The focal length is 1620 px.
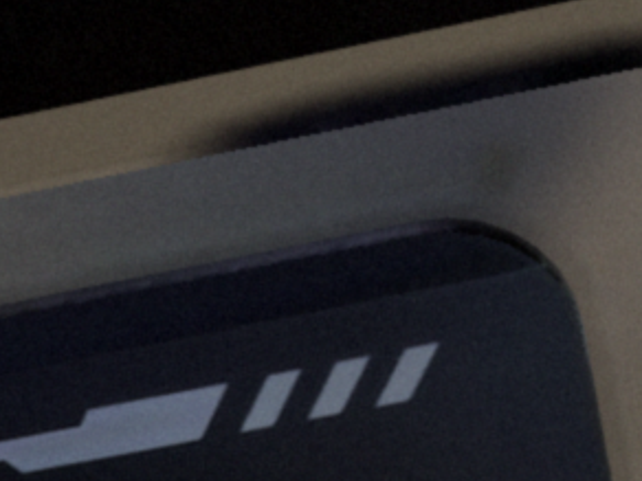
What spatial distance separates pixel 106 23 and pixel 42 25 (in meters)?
0.037

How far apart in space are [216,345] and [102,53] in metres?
0.779

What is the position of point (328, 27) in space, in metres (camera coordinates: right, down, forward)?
(0.005, -0.124, 0.945)

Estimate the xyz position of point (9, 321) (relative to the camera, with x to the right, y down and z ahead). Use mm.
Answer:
(-37, 10, 197)

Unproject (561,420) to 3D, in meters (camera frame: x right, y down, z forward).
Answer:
(0.030, 0.022, 0.199)

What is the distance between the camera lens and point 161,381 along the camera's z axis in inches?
7.84

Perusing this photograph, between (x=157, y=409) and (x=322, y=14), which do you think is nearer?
(x=157, y=409)

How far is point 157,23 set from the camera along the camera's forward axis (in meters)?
0.949

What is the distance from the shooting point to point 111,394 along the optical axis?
0.657ft

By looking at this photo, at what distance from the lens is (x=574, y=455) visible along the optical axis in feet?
0.659

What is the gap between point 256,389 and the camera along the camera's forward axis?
0.653 ft

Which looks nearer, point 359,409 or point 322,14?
point 359,409

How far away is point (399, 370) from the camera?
19.7 centimetres

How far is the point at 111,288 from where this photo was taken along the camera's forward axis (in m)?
0.196

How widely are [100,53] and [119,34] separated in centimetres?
1.7

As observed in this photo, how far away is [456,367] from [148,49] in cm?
77.8

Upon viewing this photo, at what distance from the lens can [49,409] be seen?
0.661 ft

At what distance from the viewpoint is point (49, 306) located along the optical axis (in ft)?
0.643

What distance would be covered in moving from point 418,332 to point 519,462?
0.022 m
